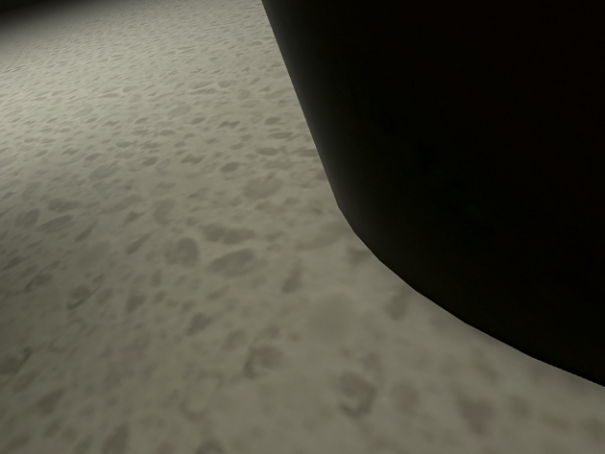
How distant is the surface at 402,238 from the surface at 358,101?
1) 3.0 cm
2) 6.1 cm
2) 6.1 cm

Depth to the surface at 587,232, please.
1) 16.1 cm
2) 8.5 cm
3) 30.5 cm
2) 8.5 cm

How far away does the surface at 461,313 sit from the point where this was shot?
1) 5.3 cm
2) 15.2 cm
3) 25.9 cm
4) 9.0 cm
2) 15.2 cm

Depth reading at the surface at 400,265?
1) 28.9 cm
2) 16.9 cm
2) 16.9 cm

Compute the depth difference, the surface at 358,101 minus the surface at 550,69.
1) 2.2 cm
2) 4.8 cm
2) 4.8 cm

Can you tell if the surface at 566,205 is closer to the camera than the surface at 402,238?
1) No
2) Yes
2) Yes

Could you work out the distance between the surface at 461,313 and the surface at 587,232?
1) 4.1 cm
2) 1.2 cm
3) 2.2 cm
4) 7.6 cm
4) 7.6 cm

